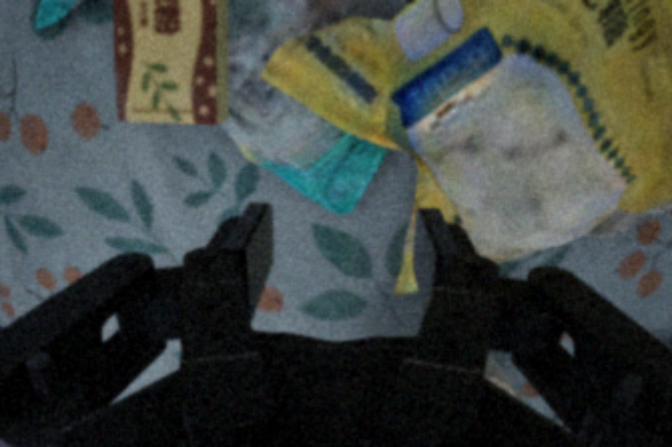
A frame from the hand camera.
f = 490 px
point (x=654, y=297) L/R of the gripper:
right
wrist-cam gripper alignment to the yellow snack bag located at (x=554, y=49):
right 8.8 cm and up 5.9 cm
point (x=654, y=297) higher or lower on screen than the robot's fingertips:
lower
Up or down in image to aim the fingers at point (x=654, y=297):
down
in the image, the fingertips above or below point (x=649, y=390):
above
